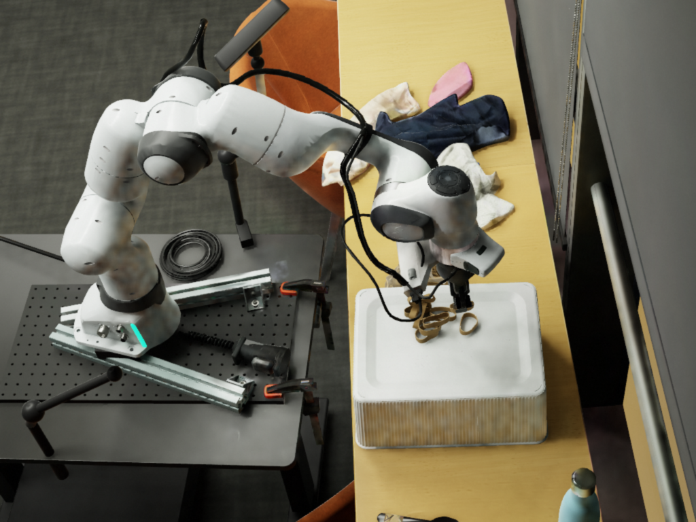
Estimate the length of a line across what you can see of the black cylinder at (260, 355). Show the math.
Real size ≈ 12.1 cm
Endpoints: (232, 348), (288, 363)
Apparent size = √((288 - 232)² + (363 - 348)²) = 58 px
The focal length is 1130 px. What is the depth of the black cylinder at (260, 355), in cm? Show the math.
Depth = focal length × real size / apparent size = 1130 × 12.1 / 58 = 235.7 cm
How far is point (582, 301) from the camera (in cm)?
268.3
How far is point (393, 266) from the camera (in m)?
2.510
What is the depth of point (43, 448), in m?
2.234
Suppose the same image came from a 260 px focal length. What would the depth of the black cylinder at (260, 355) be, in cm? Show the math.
Depth = focal length × real size / apparent size = 260 × 12.1 / 58 = 54.2 cm
